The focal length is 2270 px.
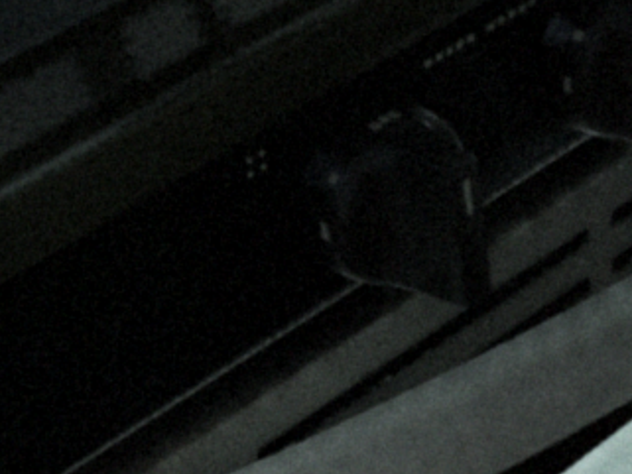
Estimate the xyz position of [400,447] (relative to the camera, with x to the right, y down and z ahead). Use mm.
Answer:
(24, 60, 648)

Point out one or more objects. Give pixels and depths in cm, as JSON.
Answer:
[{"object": "stove knob", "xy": [392, 213], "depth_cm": 61.7}]

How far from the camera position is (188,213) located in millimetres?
594

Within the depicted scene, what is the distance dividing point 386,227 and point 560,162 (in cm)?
11.4

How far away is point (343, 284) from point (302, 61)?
0.089 meters

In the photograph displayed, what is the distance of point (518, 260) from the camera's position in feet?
2.295

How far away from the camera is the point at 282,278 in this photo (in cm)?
62.9

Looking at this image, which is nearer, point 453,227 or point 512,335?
point 453,227

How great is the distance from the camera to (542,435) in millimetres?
682

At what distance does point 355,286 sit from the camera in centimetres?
65.4

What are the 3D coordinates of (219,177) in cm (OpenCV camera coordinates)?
(-2.5, -1.5, 59.7)

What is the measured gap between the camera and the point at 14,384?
575 mm

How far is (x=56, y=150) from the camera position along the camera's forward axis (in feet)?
1.777

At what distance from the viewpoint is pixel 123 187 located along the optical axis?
1.827 feet

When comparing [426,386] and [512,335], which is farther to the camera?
[512,335]

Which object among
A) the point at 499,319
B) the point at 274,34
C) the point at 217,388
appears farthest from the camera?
the point at 499,319

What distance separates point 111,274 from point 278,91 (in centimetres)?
6.3

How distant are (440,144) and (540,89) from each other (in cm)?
7.8
